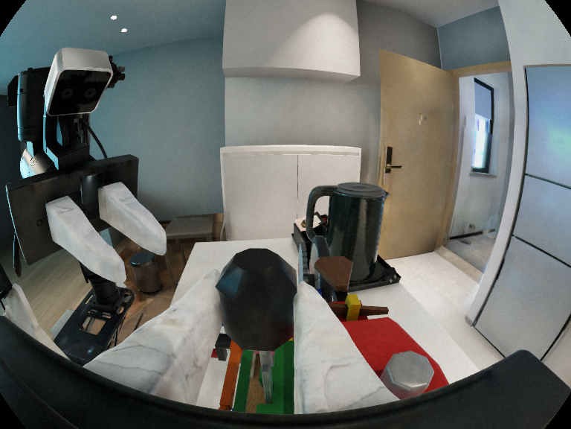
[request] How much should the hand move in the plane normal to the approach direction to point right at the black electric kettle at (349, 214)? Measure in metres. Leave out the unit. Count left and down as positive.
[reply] [-0.15, 0.04]
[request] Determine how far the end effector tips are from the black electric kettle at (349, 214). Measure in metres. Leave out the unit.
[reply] 0.44
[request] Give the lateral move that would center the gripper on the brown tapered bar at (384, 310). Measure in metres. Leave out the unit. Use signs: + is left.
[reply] -0.11
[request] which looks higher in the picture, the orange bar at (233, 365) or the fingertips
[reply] the fingertips
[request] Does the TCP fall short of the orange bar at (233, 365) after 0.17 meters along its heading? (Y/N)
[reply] N
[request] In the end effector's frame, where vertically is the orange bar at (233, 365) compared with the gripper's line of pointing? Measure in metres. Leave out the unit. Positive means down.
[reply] 0.13
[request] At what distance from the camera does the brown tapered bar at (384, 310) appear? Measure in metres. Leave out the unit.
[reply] 0.20
